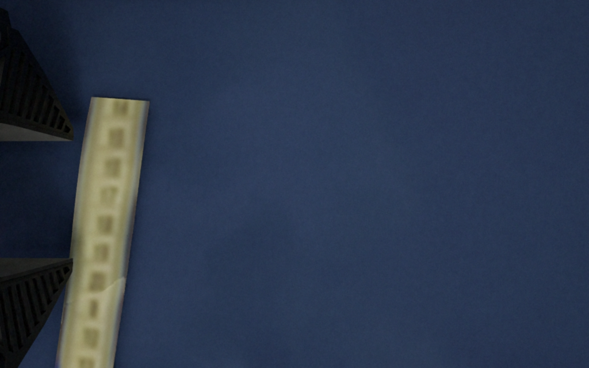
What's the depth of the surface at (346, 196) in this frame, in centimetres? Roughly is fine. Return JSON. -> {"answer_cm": 21}
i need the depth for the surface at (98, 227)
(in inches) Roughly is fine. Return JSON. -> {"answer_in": 8}
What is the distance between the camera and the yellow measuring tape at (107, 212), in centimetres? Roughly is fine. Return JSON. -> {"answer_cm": 21}
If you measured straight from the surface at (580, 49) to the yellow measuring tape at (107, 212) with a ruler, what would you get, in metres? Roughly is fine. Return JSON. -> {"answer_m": 0.17}
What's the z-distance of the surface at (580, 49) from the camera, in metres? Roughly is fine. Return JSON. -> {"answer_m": 0.21}
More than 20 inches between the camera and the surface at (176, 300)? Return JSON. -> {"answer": false}
